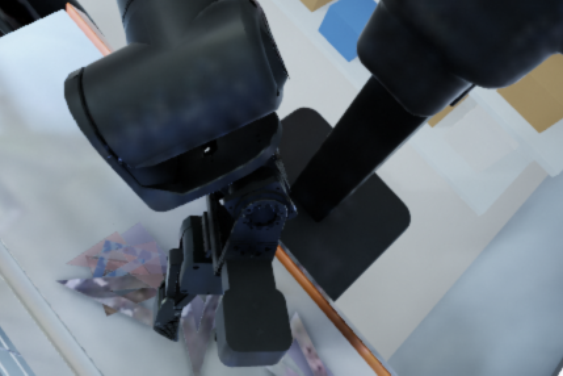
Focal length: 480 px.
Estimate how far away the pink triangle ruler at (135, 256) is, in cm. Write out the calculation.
Real size ≈ 3.9 cm
Endpoints: (127, 272), (144, 243)
Apparent size = √((144 − 127)² + (272 − 243)²) = 34 px
Distance from the camera = focal length × real size ÷ apparent size = 480 × 3.9 ÷ 34 = 55.1 cm
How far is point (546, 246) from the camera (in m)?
1.555
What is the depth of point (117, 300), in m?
0.558
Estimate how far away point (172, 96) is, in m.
0.277
